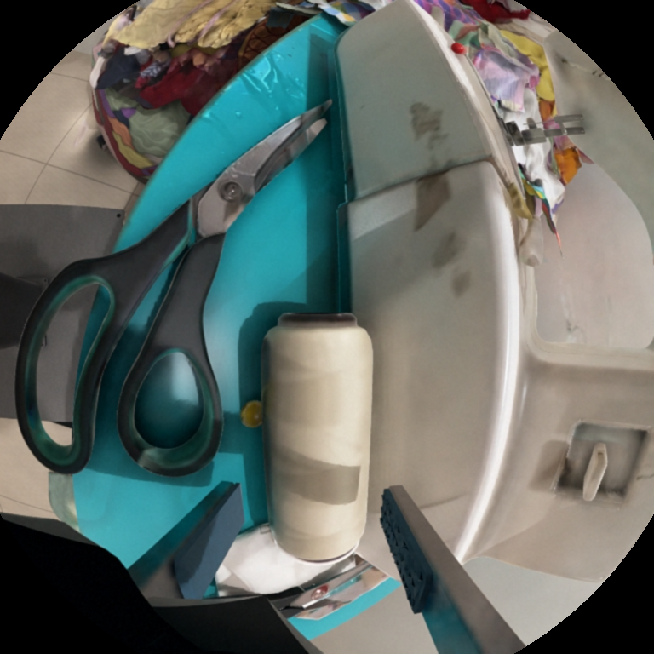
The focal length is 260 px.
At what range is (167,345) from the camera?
3.23 inches

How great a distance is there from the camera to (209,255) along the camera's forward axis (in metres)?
0.091

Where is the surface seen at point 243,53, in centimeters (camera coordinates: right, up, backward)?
(-15.8, 51.4, -27.2)

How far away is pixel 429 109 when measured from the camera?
0.268 feet

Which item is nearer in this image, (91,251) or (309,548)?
(309,548)

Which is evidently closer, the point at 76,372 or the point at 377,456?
the point at 377,456

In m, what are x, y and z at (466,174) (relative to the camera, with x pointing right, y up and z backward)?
(0.054, 0.059, -0.078)

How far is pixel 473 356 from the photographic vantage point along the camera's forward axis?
0.085 m

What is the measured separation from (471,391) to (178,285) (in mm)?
116

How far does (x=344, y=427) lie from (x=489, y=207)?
0.099 meters

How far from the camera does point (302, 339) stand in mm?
94

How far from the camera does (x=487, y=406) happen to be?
0.262 feet

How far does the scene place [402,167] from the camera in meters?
0.098

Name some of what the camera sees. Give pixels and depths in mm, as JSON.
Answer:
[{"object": "cream thread spool", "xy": [314, 387], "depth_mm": 92}]

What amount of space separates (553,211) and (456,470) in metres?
0.564

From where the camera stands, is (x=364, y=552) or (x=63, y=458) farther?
(x=364, y=552)

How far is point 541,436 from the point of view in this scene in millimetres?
92

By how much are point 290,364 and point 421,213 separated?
8.0 cm
